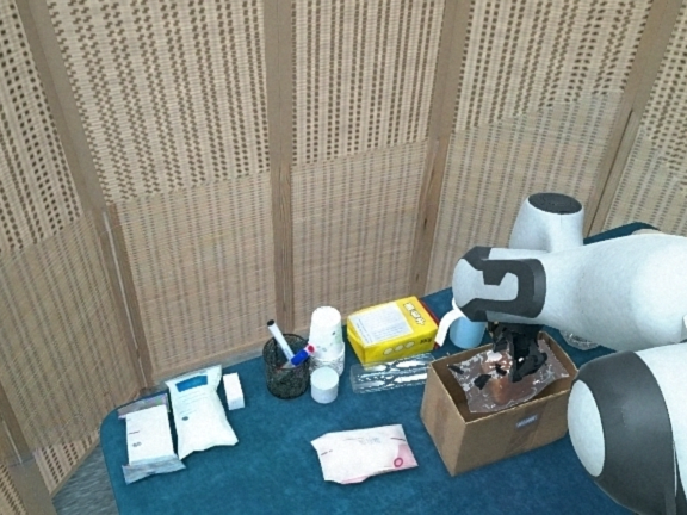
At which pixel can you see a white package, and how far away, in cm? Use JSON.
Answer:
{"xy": [140, 428], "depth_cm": 115.3}

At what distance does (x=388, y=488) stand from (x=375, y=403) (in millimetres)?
175

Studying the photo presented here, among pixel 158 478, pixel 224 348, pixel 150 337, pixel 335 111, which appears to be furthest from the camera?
pixel 224 348

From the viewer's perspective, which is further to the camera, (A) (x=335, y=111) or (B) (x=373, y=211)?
(B) (x=373, y=211)

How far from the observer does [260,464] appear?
1.144 metres

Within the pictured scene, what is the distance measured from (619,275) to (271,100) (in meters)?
1.299

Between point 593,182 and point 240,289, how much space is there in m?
1.107

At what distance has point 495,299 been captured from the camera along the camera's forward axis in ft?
2.442

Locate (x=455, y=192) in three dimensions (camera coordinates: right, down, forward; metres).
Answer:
(0.353, -0.206, 2.093)

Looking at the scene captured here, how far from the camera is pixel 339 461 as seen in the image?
3.658 ft

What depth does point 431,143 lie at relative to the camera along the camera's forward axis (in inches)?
78.28

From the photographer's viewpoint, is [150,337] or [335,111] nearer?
[335,111]

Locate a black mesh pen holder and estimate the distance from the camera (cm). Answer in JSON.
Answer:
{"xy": [290, 390], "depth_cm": 123.1}

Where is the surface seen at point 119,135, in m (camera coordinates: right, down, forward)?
(-0.544, -0.297, 1.574)

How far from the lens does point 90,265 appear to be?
5.594 ft

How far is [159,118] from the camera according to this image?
1594mm

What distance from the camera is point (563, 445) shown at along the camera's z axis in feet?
3.927

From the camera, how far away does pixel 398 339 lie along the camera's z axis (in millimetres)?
1297

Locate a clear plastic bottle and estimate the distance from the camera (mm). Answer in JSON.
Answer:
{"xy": [398, 374], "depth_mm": 1249}

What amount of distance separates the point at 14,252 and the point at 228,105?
2.031ft
